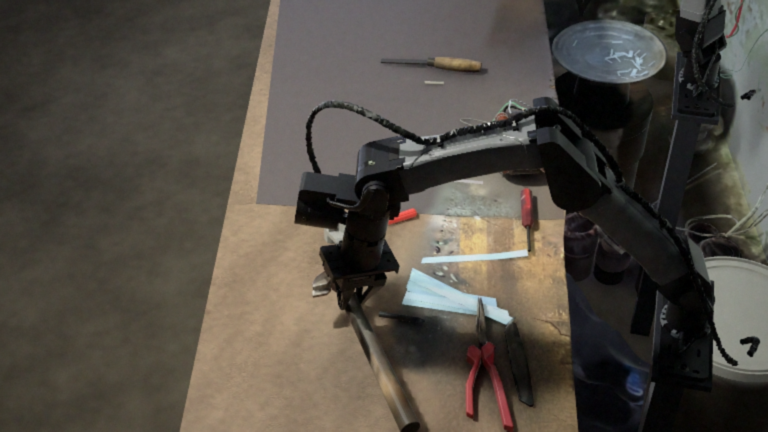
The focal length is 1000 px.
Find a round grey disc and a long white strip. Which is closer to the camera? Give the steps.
Round grey disc: at (582, 65), depth ~ 247.5 cm
Long white strip: at (433, 260), depth ~ 160.4 cm
Compare the depths: 160.4 < 247.5
Closer to the camera: long white strip
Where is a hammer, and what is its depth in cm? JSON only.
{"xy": [383, 378], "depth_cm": 135.2}
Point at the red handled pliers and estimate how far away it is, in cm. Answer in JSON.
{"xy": [487, 356], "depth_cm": 143.8}
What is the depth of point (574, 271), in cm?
250.8
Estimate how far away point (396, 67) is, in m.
1.990
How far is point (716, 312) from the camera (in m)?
1.860
